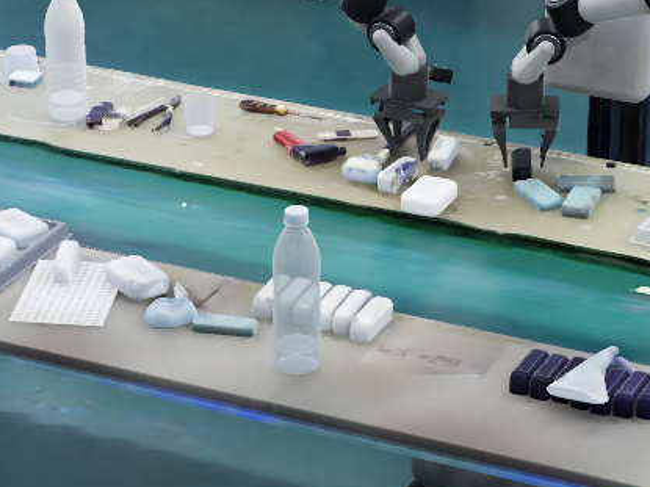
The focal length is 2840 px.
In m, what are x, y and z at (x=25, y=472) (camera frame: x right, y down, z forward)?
(-0.517, 0.395, 4.894)

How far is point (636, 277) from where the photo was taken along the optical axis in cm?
398.0

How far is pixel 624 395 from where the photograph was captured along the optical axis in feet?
11.68

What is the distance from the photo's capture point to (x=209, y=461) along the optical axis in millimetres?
4929

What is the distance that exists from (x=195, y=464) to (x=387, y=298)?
1.09 metres

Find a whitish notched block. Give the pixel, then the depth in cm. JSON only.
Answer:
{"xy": [409, 166], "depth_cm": 422.5}

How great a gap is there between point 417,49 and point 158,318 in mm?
643

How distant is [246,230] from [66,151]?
40.2 centimetres

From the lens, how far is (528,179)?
4201 mm

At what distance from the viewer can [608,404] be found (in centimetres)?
356.5

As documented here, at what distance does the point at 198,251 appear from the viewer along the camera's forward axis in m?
4.04

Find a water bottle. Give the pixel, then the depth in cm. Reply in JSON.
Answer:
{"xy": [301, 254], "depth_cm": 359.5}

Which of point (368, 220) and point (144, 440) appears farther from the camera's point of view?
point (144, 440)

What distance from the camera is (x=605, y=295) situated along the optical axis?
3.93 meters

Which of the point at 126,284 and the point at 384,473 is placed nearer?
the point at 126,284

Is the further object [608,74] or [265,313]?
[608,74]

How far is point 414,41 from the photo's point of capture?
416.2 cm

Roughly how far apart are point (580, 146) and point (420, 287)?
2.29 meters

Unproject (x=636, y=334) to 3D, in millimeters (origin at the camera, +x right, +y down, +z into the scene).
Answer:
(419, 122, 3824)
